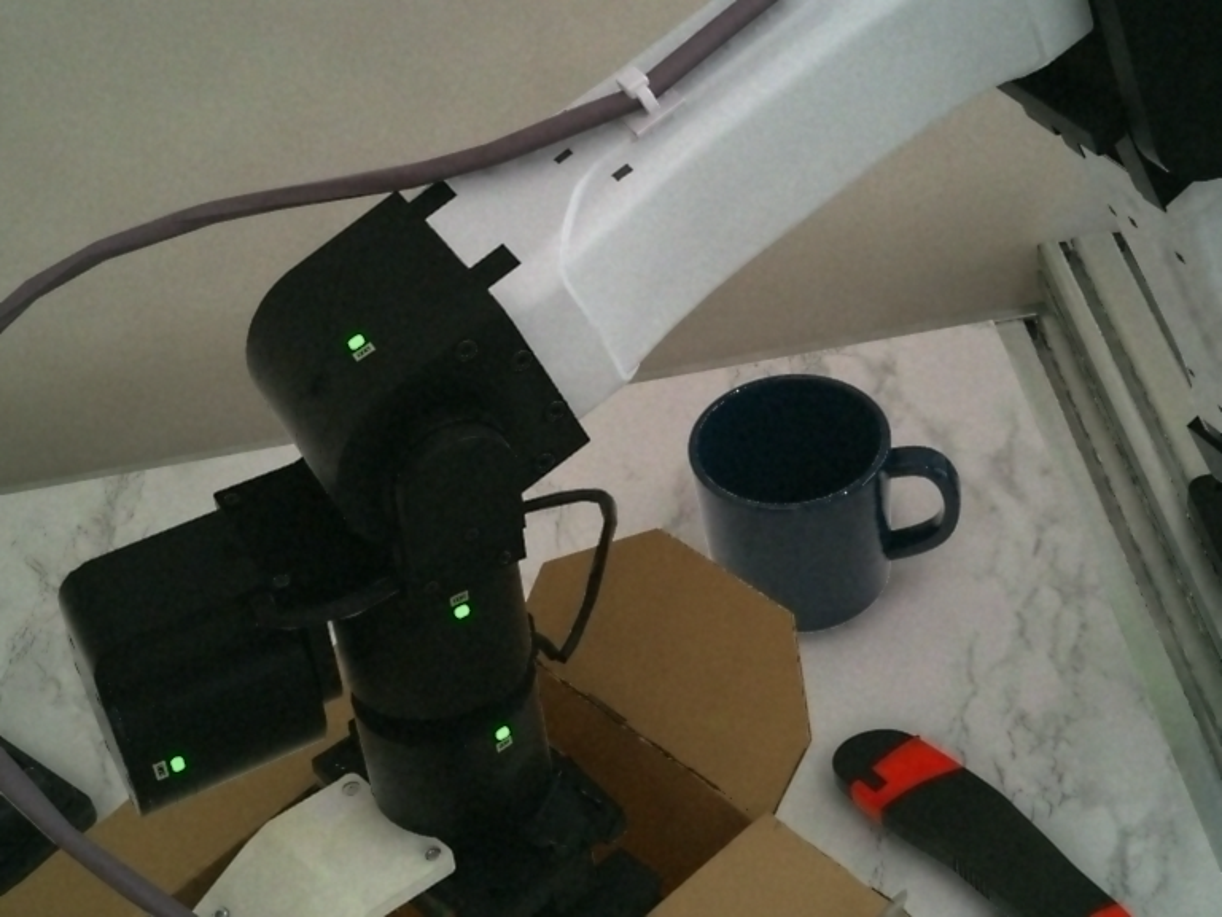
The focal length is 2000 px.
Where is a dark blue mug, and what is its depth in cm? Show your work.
Pixel: (783, 481)
Edge pixels: (708, 407), (890, 560)
Size in pixels = sqrt((890 - 708)^2 + (560 - 407)^2) = 238 px
Real size: about 10.9 cm
Depth = focal length * real size / size in pixels = 2000 * 10.9 / 238 = 91.6 cm
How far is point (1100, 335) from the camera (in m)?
1.046
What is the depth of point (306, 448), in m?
0.519
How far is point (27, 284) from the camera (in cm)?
55.9
